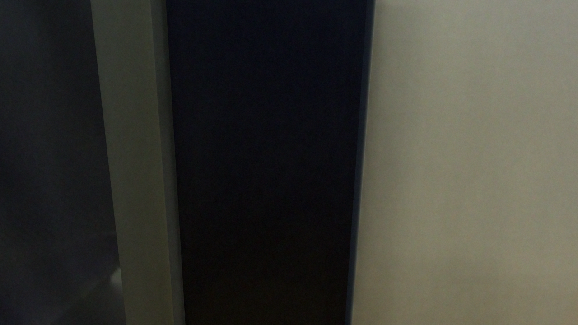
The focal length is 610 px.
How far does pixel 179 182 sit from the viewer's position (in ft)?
0.32

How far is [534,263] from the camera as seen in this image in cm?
11.5

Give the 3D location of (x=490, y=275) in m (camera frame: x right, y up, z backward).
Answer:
(0.040, -0.022, -0.119)

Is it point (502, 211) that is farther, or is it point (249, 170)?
point (502, 211)

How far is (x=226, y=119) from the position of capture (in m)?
0.09

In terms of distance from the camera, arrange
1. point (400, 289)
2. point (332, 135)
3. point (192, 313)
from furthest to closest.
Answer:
1. point (400, 289)
2. point (192, 313)
3. point (332, 135)

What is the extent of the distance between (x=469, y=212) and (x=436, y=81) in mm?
26

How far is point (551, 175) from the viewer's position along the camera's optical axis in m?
0.11

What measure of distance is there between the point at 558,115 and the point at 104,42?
91mm

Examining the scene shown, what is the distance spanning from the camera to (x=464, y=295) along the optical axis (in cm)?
12.3

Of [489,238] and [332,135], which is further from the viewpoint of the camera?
[489,238]

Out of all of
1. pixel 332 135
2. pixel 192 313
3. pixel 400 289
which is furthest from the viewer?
pixel 400 289

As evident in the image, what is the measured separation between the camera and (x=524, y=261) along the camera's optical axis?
11.6cm

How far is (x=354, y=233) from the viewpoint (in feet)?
0.29

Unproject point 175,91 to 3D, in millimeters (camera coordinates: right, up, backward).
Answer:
(-17, 11, -90)

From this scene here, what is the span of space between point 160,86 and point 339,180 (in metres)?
0.06

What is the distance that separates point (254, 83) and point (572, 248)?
0.07 m

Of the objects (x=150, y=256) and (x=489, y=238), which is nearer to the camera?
(x=489, y=238)

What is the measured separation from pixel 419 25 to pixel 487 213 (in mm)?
37

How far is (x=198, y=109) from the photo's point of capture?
0.09 meters

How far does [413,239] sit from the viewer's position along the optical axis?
12.3 centimetres

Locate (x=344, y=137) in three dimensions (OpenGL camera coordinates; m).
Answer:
(0.008, 0.003, -0.082)

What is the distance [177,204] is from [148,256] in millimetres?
15
